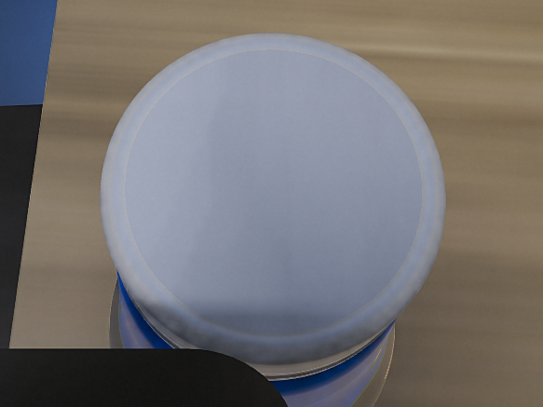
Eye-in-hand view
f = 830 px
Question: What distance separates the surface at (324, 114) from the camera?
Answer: 9.9 cm

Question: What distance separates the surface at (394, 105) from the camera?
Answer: 9.9 cm

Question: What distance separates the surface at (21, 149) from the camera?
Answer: 82.3 cm

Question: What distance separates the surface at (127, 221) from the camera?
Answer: 9.4 cm

